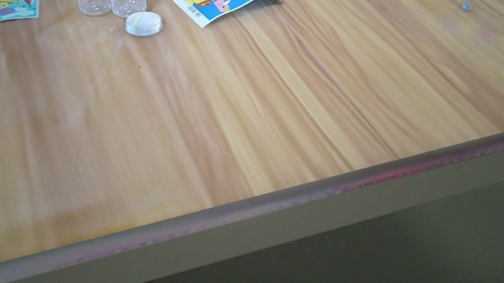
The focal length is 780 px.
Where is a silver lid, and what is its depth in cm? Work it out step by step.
Position in the image: (152, 26)
Edges: (125, 23), (162, 23)
Size in the image = 162 - 125 = 37 px
True size ≈ 5.6 cm
Distance = focal length · true size / size in the image = 780 · 5.6 / 37 = 118.1 cm
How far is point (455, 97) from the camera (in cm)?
103.7
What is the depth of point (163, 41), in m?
1.166
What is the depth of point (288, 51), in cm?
113.7
